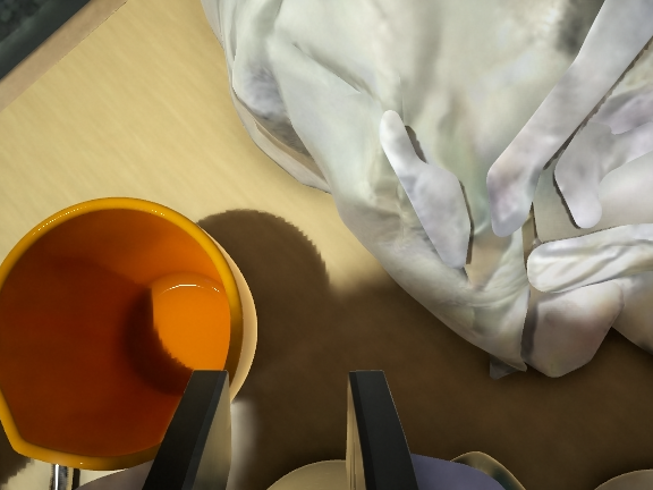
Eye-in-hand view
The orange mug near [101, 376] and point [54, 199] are 10.7 centimetres apart.
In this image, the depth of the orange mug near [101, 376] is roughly 21.3 centimetres.
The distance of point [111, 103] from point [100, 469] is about 19.5 centimetres.
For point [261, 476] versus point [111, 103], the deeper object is point [111, 103].
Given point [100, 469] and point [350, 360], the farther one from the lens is point [350, 360].
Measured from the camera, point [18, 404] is 16.1 centimetres away.
